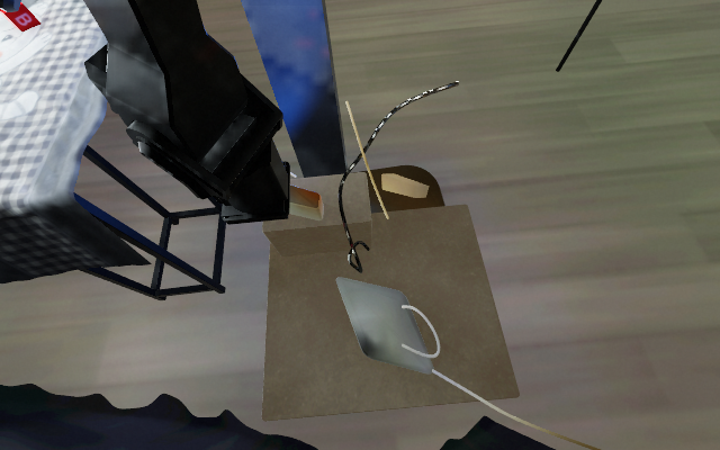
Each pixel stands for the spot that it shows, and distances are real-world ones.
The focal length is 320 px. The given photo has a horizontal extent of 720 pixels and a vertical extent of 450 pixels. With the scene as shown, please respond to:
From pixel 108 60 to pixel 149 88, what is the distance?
0.025 m

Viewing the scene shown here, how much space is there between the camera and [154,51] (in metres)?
0.160

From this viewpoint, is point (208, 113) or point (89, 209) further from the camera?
point (89, 209)

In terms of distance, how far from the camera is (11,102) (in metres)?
0.413

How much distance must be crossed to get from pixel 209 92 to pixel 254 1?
47.1 cm

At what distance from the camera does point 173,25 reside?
16.2 cm

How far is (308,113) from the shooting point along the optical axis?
0.790m

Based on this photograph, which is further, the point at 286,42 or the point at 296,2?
the point at 286,42

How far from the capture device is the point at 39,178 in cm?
35.6

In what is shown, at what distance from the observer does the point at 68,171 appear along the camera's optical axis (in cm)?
35.7

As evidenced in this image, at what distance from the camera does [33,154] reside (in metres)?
0.372

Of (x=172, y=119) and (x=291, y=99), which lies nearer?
(x=172, y=119)

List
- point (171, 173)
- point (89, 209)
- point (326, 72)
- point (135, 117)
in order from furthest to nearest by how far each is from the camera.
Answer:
point (326, 72) > point (89, 209) > point (171, 173) > point (135, 117)

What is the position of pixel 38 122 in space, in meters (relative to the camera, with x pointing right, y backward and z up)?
(-0.406, -0.399, 0.130)

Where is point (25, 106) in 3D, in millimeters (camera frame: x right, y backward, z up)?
(-435, -410, 154)

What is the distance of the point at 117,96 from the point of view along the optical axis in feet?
0.621

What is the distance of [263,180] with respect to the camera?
0.274m

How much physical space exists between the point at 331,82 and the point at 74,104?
1.521 feet

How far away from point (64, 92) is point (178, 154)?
0.362 m

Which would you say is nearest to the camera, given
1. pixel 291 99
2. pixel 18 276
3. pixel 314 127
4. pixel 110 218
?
pixel 18 276

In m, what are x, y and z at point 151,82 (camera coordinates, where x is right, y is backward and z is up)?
(-0.118, -0.178, 0.080)

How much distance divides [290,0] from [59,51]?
36.0 centimetres

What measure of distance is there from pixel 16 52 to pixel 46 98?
140 millimetres
